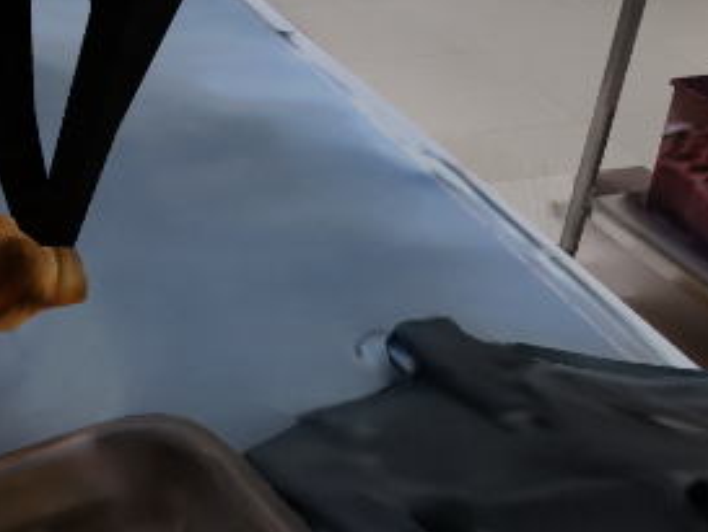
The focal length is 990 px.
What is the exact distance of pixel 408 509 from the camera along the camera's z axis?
26.2 cm

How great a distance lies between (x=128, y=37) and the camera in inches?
7.49

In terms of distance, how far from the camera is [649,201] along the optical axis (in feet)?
6.515

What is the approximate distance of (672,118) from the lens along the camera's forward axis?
190.0 centimetres

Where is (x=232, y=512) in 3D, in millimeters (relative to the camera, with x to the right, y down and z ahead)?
(-33, 66, 258)

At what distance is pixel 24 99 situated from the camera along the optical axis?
0.216 meters

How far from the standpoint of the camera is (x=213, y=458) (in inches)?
10.58

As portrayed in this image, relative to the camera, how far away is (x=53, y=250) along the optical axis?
204 mm

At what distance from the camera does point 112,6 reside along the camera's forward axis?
0.616ft

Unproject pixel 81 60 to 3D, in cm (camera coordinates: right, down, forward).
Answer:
(-5.5, -4.1, 19.6)

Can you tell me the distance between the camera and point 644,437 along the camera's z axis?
0.290 meters

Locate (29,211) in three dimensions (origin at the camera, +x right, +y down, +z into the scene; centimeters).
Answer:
(-7.3, -1.3, 21.6)
